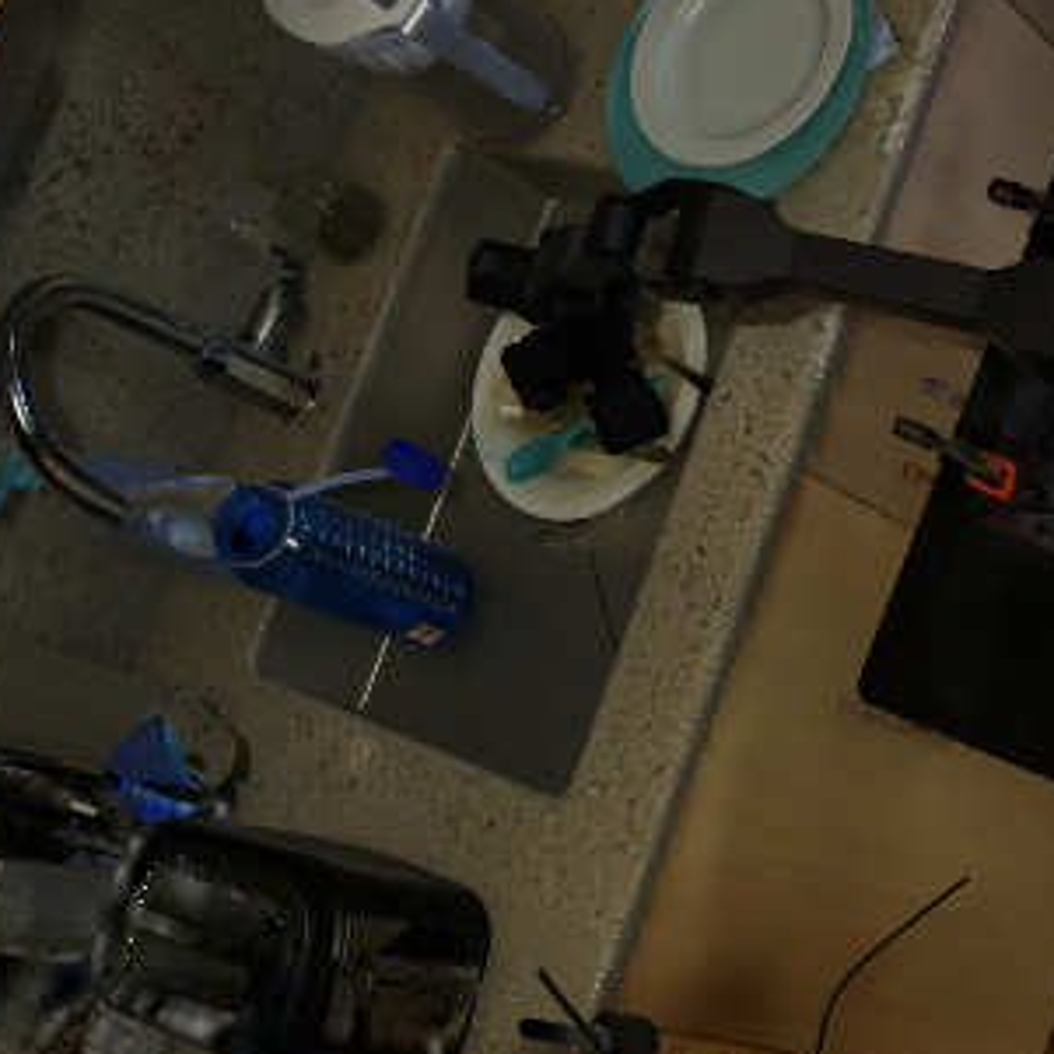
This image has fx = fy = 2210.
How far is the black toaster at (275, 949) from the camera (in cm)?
171.2
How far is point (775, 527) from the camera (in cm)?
172.6
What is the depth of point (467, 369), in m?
2.144
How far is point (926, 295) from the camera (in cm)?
150.4
